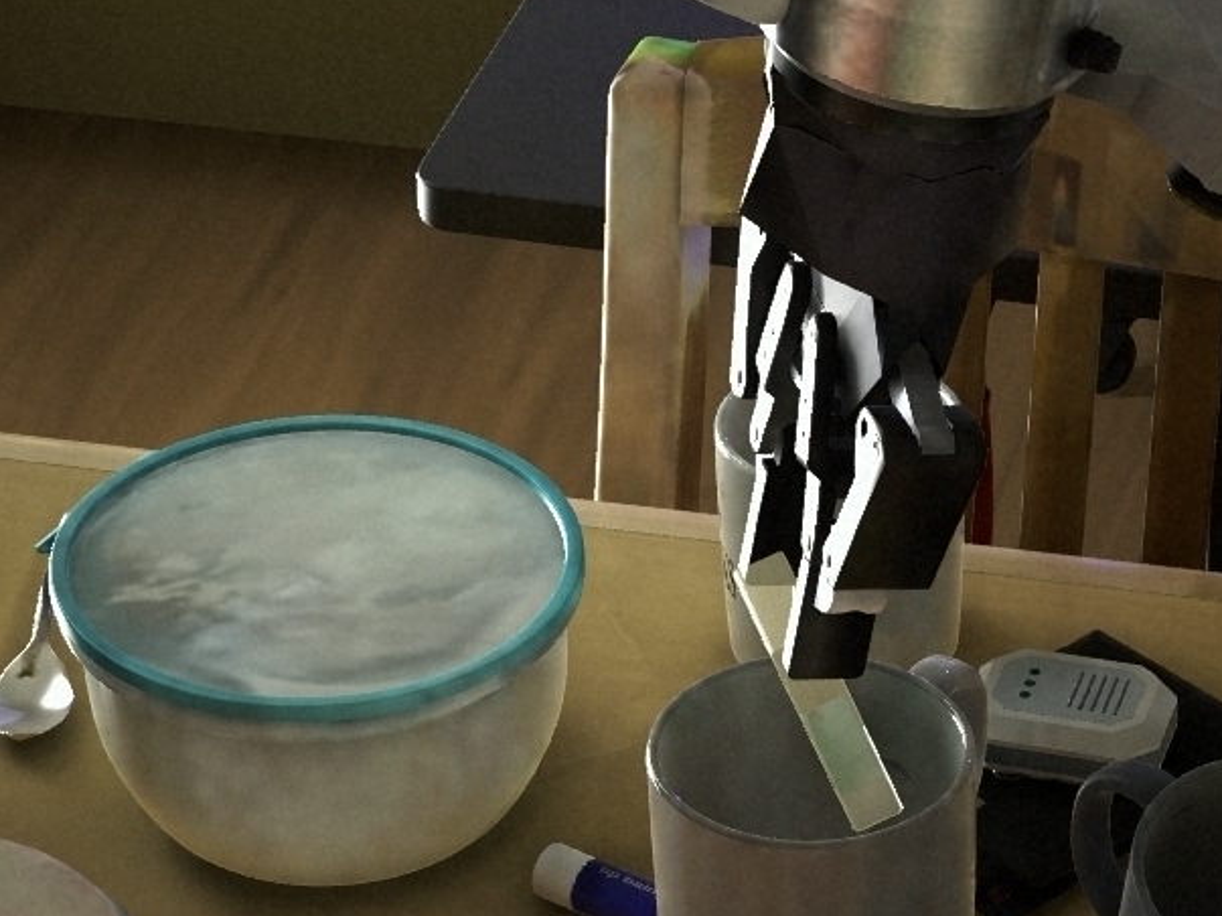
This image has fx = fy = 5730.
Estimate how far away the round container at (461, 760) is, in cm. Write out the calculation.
Real size: about 13.1 cm
Edges: (111, 762), (553, 732)
Size in the image = sqrt((553 - 111)^2 + (762 - 732)^2) = 443 px
Depth = focal length * real size / size in the image = 5730 * 13.1 / 443 = 169.4 cm
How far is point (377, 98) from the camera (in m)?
3.46
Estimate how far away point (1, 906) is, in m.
1.23
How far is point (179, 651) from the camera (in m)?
1.67
